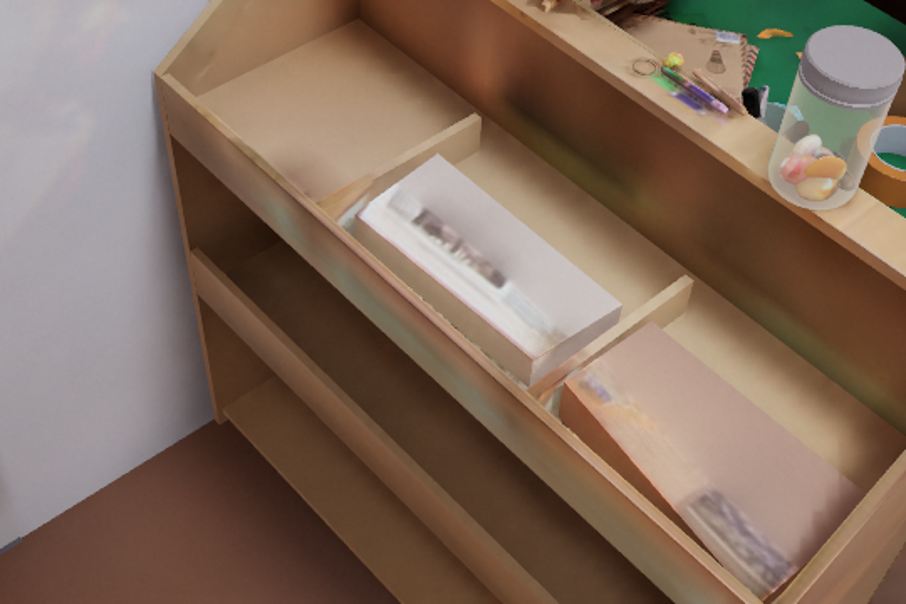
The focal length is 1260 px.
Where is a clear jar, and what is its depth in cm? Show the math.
Location: (809, 161)
Endpoints: (778, 132), (867, 161)
Apparent span = √((867 - 778)² + (161 - 132)²) = 94 px
True span ≈ 8.3 cm
Depth = focal length · true span / apparent span = 1260 · 8.3 / 94 = 111.3 cm
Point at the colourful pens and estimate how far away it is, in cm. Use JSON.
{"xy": [705, 96], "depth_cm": 124.6}
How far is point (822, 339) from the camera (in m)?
1.313
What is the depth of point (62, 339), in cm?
169.0
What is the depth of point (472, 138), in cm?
150.3
